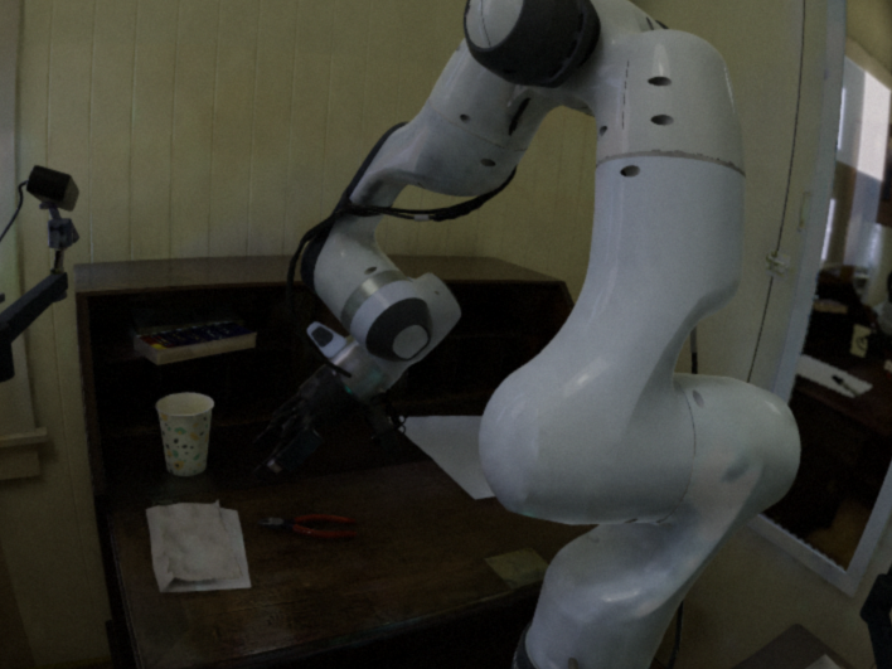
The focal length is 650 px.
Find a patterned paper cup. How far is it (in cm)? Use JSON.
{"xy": [188, 427], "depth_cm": 92.3}
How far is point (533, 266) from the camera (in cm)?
166.7
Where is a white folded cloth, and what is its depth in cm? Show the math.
Pixel: (184, 531)
Opposite edges: (151, 552), (243, 542)
Size in pixels = sqrt((243 - 151)**2 + (552 - 542)**2) = 93 px
Real size ~ 12.1 cm
Distance = focal length * real size / size in pixels = 650 * 12.1 / 93 = 84.6 cm
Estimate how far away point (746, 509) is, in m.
0.391
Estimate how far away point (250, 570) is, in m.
0.779
